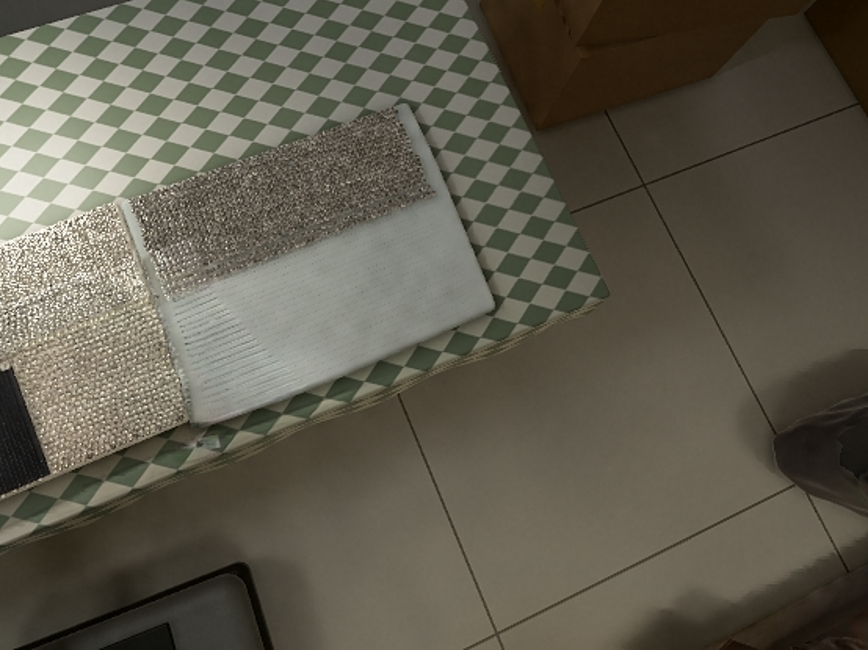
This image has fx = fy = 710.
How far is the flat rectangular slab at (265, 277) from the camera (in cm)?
92.4
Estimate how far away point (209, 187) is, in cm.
93.6
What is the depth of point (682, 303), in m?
1.757
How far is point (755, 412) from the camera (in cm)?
170.0
